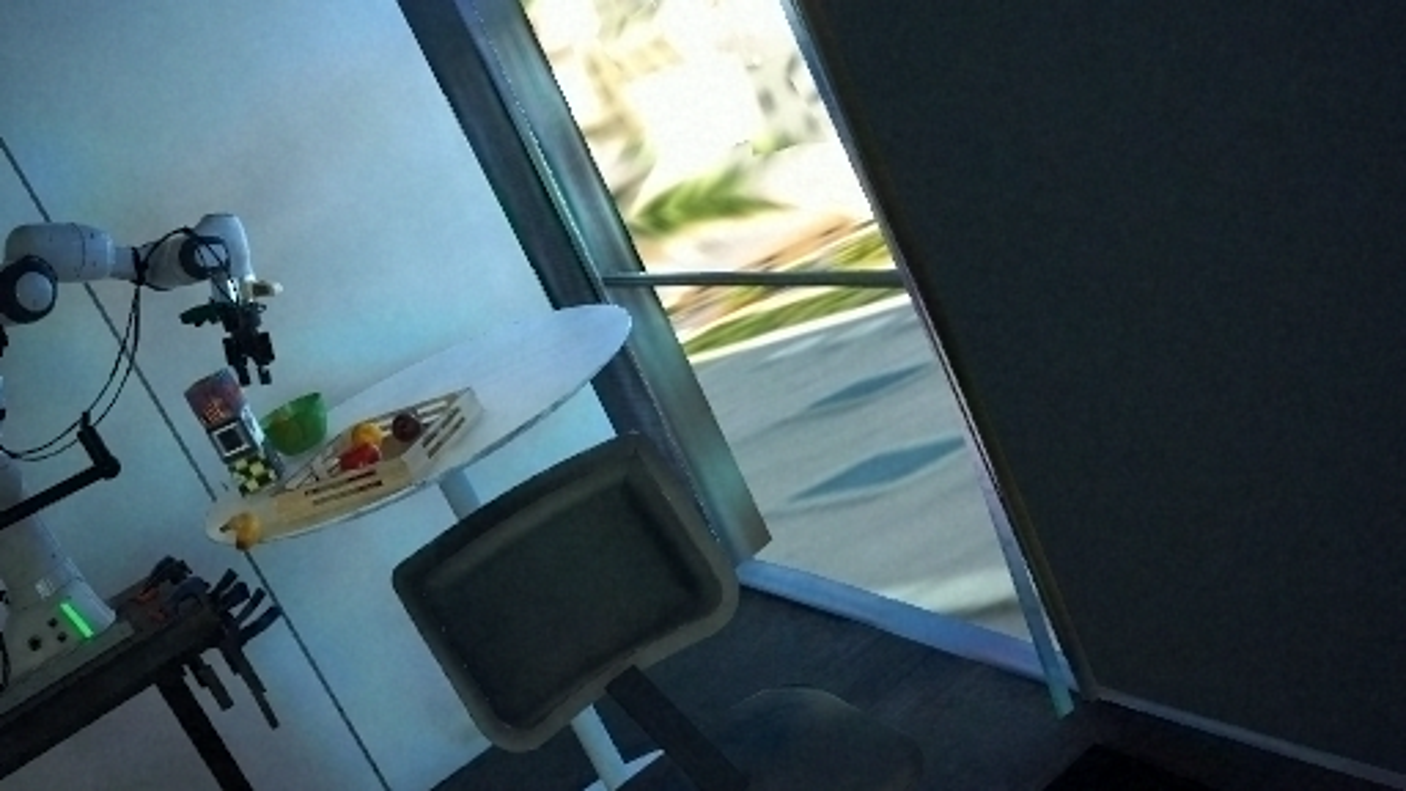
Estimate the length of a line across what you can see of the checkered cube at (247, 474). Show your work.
True span ≈ 12.1 cm
Edge pixels: (225, 486), (279, 458)
Apparent span = √((279 - 225)² + (486 - 458)²) = 61 px
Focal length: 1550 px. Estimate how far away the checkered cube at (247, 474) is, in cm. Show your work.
Depth = focal length · true span / apparent span = 1550 · 12.1 / 61 = 307.5 cm
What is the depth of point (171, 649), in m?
2.593
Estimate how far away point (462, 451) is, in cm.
268.3
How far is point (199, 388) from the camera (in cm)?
295.8
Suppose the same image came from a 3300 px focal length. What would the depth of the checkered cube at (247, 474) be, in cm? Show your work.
Depth = focal length · true span / apparent span = 3300 · 12.1 / 61 = 654.6 cm
